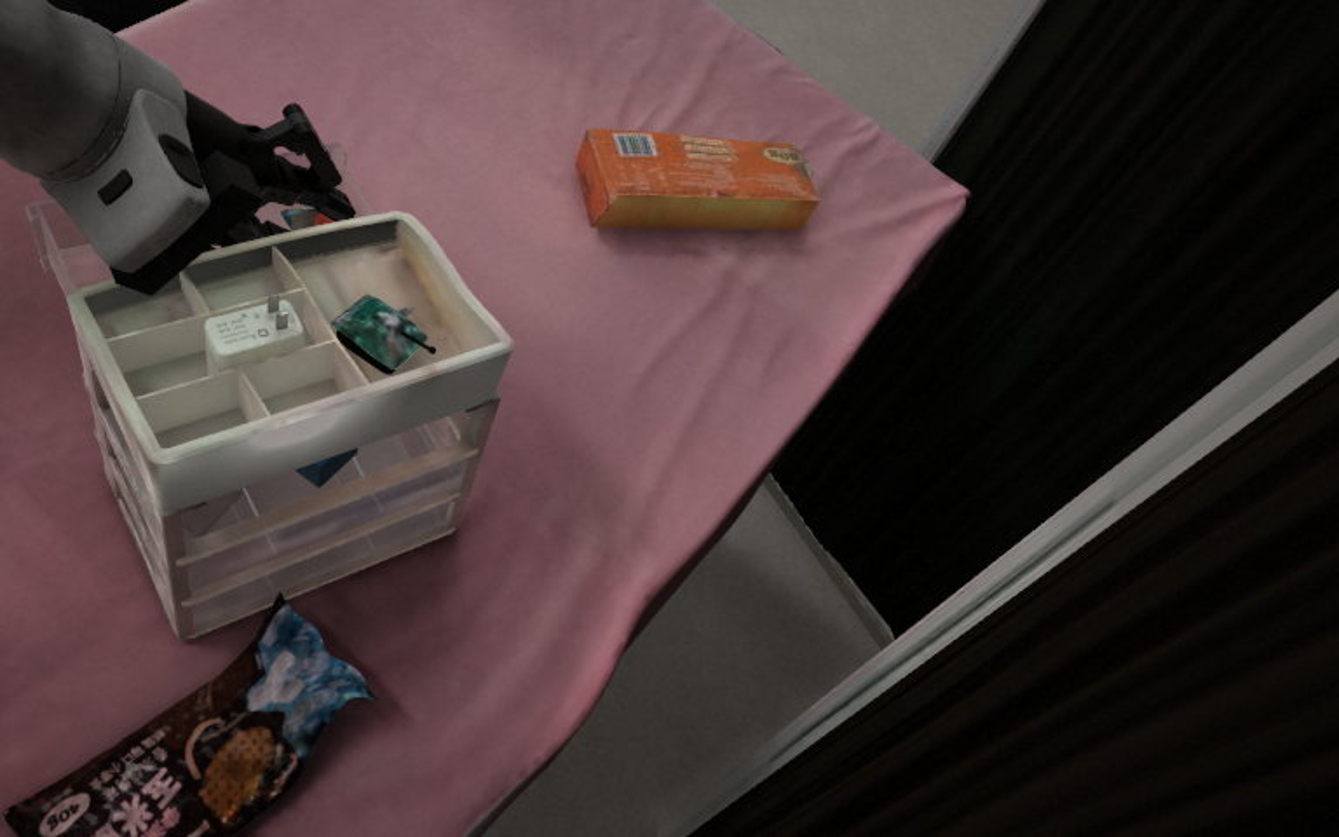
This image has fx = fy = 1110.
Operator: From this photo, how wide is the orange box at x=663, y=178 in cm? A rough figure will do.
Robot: 9 cm.
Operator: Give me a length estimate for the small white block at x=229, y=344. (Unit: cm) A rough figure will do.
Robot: 5 cm.
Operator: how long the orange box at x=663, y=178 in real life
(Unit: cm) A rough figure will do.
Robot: 24 cm.
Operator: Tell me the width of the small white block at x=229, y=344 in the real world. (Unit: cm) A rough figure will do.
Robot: 3 cm.
